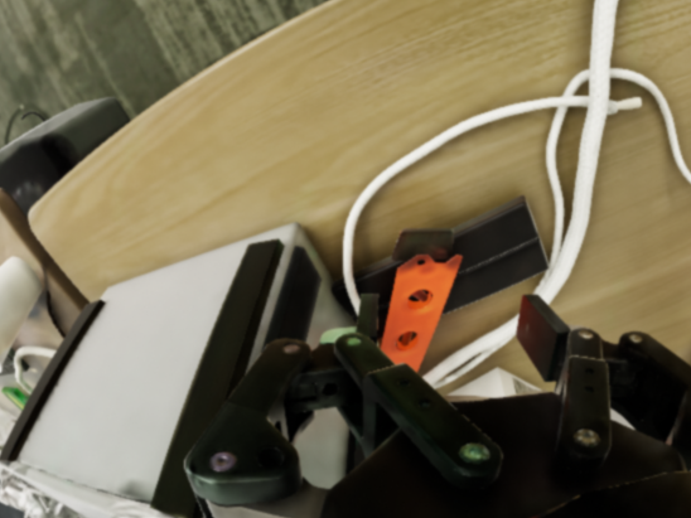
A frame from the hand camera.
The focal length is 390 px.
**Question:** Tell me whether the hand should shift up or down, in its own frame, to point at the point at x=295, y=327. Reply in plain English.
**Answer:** To aim directly at the point at x=295, y=327, the end effector must shift, in its own frame, down.

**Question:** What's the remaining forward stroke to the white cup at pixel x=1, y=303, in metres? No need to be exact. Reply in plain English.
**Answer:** The remaining forward travel before the fingers are even with the white cup at pixel x=1, y=303 is 0.07m.

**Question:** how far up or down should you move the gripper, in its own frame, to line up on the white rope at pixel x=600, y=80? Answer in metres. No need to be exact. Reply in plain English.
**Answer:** The gripper's vertical error to the white rope at pixel x=600, y=80, expressed in its own frame, is 0.11m up.

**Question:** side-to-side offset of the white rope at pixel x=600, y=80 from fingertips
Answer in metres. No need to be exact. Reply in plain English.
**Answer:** The TCP must translate sideways to align with the white rope at pixel x=600, y=80, by 0.09m right.

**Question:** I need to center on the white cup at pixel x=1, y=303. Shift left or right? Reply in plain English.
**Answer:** From the hand's current position, the white cup at pixel x=1, y=303 is to the left.

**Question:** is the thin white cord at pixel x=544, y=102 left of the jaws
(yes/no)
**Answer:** No

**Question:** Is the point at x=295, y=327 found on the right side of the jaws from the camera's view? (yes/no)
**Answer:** No

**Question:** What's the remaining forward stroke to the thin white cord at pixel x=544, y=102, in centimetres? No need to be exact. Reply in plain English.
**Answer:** Along the gripper's pointing direction, the thin white cord at pixel x=544, y=102 lies ahead of the fingertips by 6cm.

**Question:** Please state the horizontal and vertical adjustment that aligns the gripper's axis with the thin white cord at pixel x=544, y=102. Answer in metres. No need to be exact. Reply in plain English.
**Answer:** To center the thin white cord at pixel x=544, y=102 on the tool axis, the gripper moves 0.06m right and 0.10m up.

